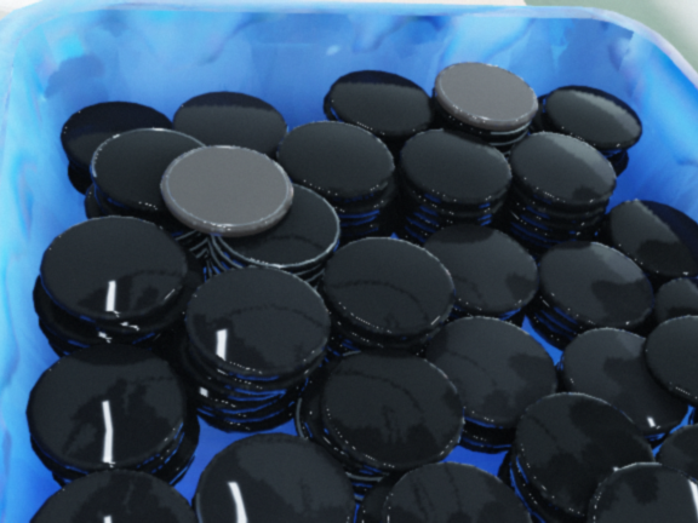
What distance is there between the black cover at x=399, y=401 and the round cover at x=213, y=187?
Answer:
0.08 meters.
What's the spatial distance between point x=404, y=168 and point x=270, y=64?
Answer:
0.07 meters.
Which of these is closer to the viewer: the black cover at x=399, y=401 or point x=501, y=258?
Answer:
The black cover at x=399, y=401.
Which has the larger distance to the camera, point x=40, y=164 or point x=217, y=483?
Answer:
Point x=40, y=164.
